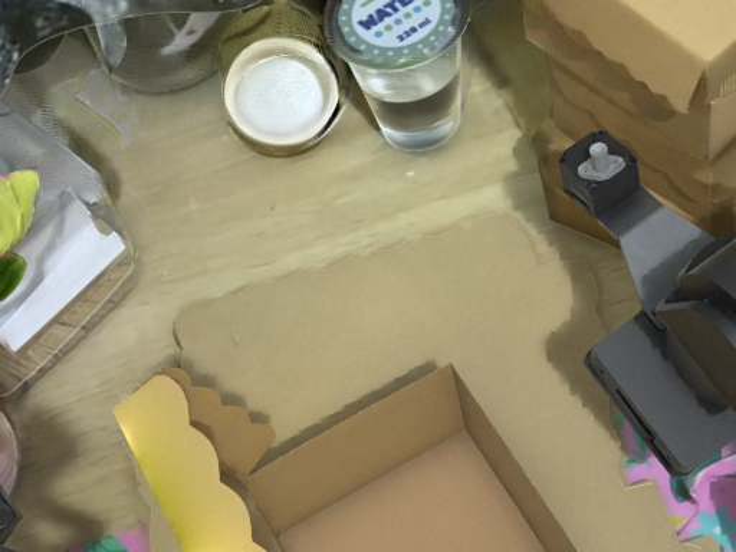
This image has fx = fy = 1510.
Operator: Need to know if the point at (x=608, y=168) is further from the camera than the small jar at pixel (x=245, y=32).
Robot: No
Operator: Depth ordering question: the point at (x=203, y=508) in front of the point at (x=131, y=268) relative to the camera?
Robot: Yes
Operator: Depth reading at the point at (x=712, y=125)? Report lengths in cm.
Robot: The camera is 63.5 cm from the point at (x=712, y=125).
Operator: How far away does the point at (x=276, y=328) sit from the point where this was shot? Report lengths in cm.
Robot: That's 81.2 cm.
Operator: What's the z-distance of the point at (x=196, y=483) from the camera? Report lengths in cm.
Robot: The camera is 56.7 cm from the point at (x=196, y=483).
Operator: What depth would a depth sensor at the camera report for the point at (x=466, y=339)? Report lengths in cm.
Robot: 78.9 cm.
